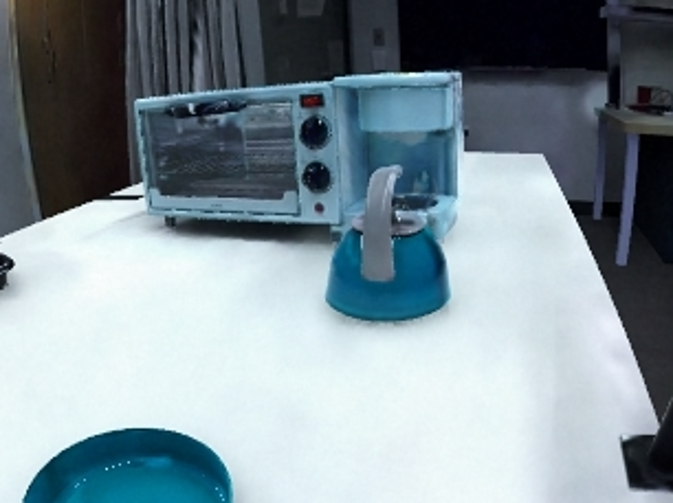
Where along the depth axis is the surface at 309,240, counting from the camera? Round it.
68 centimetres
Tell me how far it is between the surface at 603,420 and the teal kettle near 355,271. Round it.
24 centimetres
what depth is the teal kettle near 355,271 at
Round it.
46 centimetres
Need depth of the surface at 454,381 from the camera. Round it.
36 centimetres
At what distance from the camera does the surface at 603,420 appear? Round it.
30 centimetres
